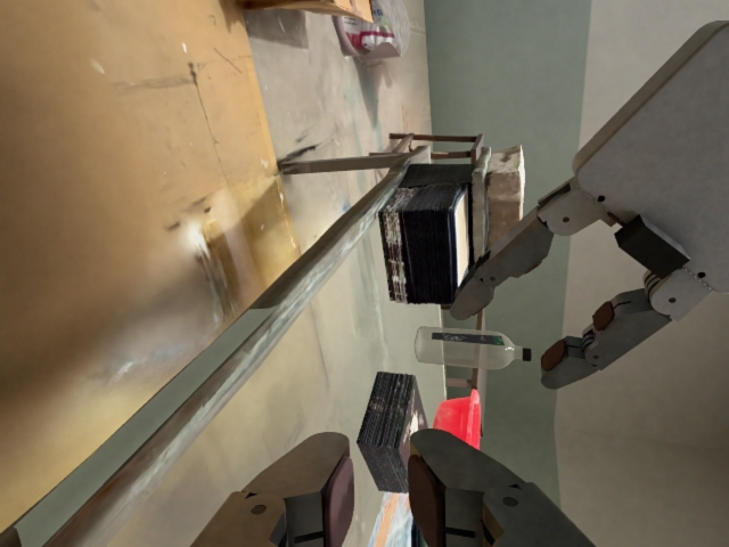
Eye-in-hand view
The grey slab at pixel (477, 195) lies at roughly 678 mm from the camera.
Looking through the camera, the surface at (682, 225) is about 299 mm away.
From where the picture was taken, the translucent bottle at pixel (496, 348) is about 856 mm away.
